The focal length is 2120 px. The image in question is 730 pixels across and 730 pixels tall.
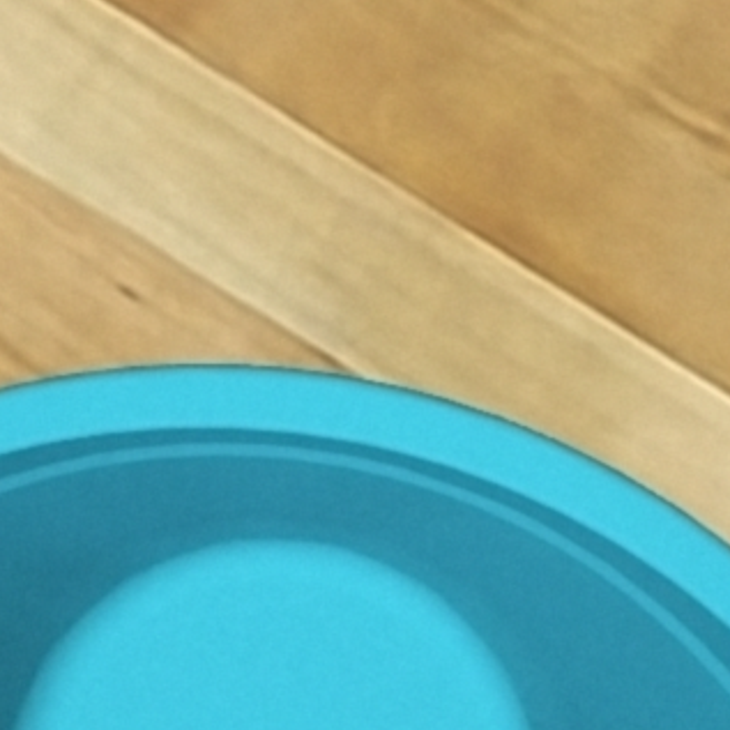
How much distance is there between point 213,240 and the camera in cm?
31.2

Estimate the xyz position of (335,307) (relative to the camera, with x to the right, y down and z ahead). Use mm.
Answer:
(-4, -8, 312)

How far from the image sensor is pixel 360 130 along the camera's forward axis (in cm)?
31.3

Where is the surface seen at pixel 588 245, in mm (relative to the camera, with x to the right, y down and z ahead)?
(33, -17, 313)

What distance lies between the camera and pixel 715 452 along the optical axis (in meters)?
0.312

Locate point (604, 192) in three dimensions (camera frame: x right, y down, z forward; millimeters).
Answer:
(35, -25, 314)

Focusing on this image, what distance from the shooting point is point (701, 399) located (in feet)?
1.025

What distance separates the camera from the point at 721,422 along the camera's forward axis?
31.2 centimetres

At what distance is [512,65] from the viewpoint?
1.031ft

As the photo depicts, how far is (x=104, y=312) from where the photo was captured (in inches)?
12.26

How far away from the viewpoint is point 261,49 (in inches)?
12.35

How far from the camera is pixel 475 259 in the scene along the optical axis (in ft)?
1.026

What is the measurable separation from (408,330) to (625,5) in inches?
2.23
